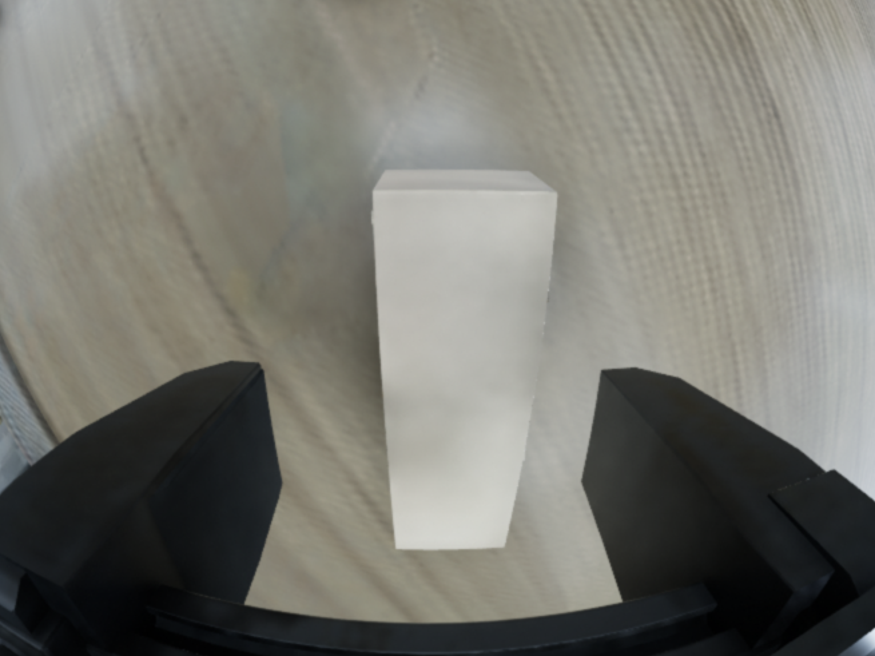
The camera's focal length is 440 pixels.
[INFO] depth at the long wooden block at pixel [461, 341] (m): 0.07
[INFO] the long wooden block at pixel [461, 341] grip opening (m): 0.03
